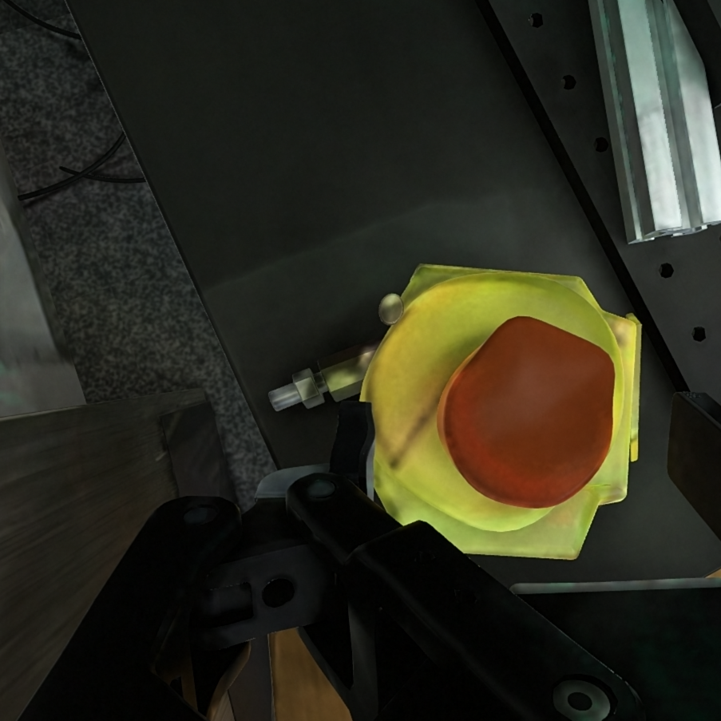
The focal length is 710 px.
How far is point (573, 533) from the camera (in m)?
0.19
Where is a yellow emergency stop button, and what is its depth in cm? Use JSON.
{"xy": [525, 402], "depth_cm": 16.3}
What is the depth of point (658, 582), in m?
0.10
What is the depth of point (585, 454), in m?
0.16
